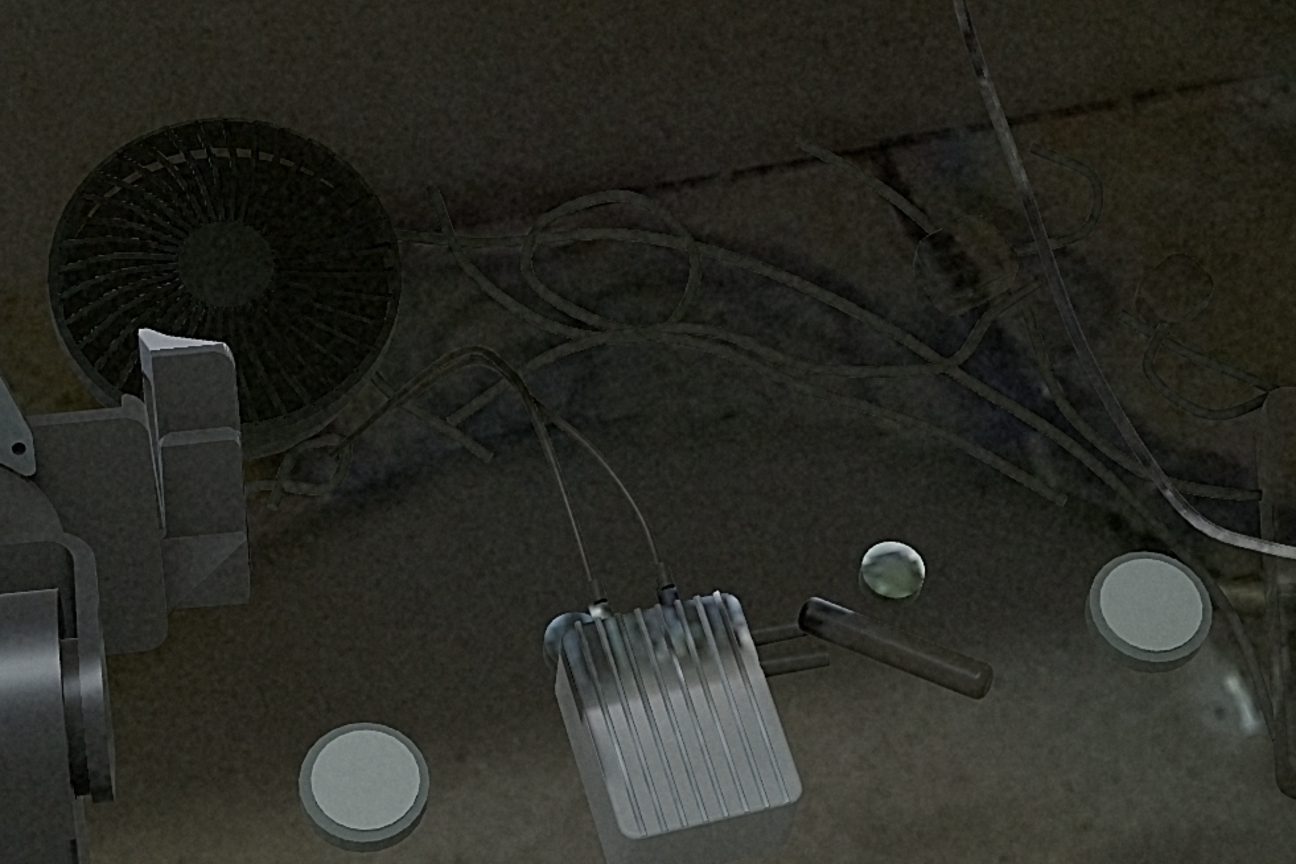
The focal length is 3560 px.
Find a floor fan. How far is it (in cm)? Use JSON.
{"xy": [235, 275], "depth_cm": 208.8}
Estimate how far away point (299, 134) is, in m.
2.146
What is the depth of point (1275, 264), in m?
2.252
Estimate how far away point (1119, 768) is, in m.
2.048
